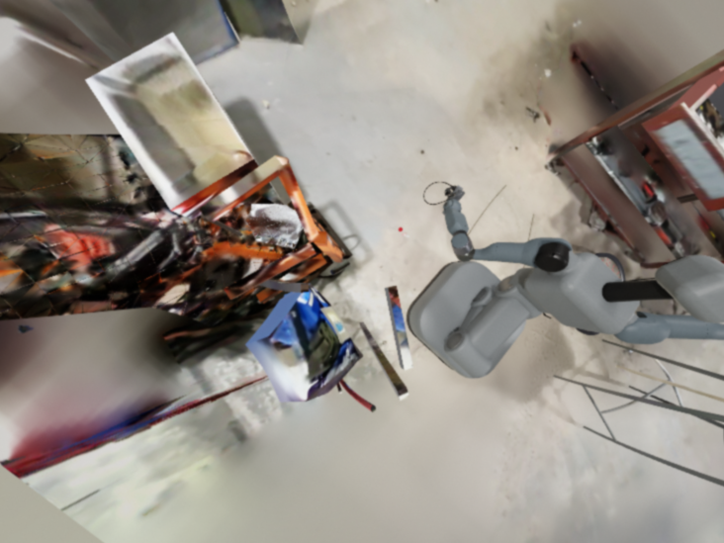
Less than 200 cm between the lens and the point at (241, 246)? Yes or no?
Yes.
which one closer to camera, the point at (306, 219) or the point at (680, 160)?
The point at (306, 219) is the nearer one.
What's the camera's distance to the point at (267, 181)?
77.9 cm or so.
Which one is closer to the lens, the point at (137, 195) or the point at (460, 255), in this image?
The point at (137, 195) sits closer.
Work out how far the point at (319, 255) is from the camera's viewpoint.
The camera is 108.6 cm from the point at (319, 255).
